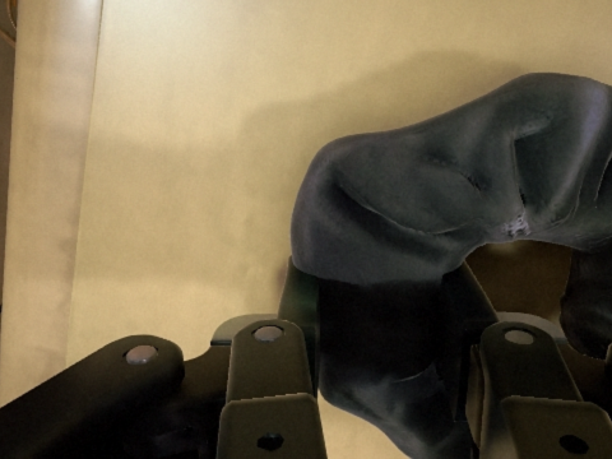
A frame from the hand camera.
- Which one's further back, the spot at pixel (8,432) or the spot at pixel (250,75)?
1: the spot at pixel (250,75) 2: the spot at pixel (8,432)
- 1
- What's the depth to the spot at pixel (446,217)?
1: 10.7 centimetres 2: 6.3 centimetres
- 1
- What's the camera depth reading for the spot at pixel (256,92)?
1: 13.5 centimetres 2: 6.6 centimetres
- 1
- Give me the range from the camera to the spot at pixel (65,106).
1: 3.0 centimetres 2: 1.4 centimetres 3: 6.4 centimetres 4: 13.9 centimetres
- 4
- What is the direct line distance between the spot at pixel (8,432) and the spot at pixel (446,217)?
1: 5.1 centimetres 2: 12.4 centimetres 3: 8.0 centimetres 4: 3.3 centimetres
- 3
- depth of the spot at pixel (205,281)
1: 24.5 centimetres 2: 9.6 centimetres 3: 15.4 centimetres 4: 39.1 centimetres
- 3
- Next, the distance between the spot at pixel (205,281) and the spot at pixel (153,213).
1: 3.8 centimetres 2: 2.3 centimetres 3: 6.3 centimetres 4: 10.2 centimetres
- 2
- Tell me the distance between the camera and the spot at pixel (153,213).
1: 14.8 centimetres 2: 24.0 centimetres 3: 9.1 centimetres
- 1
